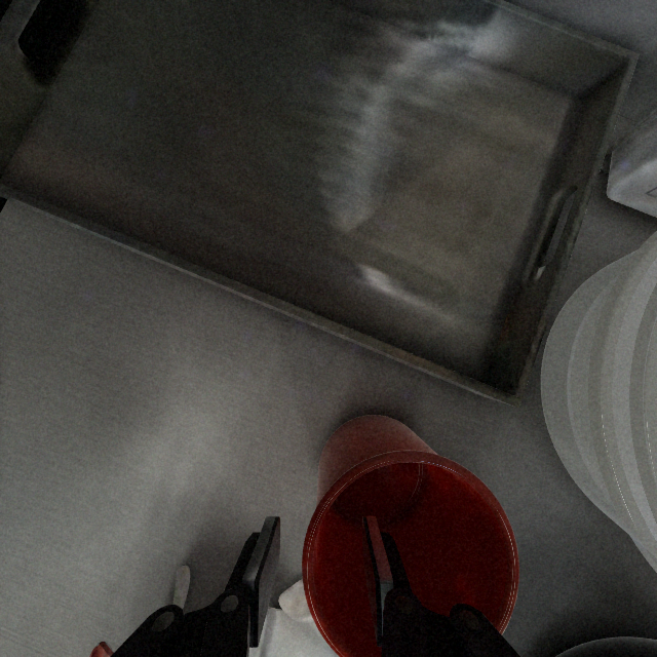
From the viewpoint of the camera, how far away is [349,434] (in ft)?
0.497

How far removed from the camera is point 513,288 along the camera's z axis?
0.187 metres

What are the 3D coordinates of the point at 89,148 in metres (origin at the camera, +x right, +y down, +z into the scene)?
(-0.187, -0.141, 0.189)

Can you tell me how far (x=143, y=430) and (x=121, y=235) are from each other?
137 millimetres

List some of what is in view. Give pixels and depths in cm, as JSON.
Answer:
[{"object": "clear plastic container", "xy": [587, 433], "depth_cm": 14.1}]

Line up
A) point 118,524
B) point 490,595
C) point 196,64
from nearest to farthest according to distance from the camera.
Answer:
point 490,595
point 118,524
point 196,64

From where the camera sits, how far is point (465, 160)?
0.194 m

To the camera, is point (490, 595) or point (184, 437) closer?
point (490, 595)

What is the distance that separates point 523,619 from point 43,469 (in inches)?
14.34

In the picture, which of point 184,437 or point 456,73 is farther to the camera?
point 456,73

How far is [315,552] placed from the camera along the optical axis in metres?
0.104

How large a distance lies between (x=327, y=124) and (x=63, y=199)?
21.4 cm

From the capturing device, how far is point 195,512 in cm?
17.5

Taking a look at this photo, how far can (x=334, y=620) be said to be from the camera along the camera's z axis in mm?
101

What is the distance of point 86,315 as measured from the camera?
18.4 centimetres

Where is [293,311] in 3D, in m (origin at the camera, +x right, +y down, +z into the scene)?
(-0.022, -0.011, 0.151)

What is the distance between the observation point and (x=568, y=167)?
0.185 m

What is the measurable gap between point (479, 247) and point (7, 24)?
364 mm
